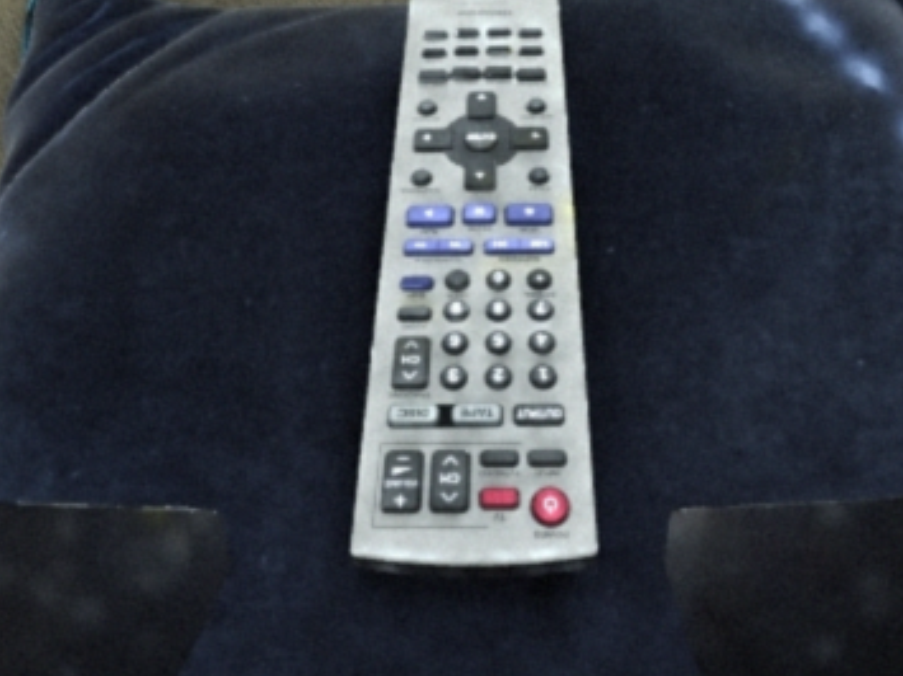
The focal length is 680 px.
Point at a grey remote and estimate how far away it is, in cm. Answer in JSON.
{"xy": [479, 481], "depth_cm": 14.2}
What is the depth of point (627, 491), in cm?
15.4
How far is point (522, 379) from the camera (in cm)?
15.4
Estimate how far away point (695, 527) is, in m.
0.10
